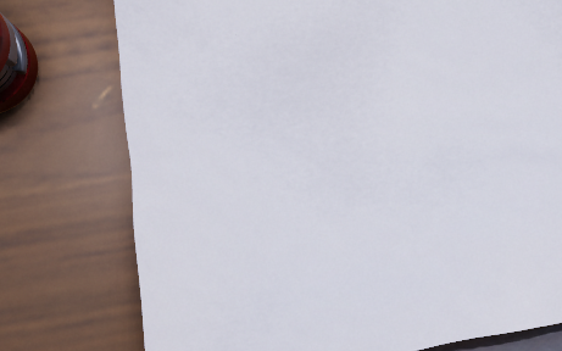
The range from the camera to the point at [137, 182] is 210 millimeters.
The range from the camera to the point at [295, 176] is 207 millimeters.
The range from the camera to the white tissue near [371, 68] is 211 millimeters.
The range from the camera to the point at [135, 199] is 208 millimeters.
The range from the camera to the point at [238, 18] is 220 millimeters.
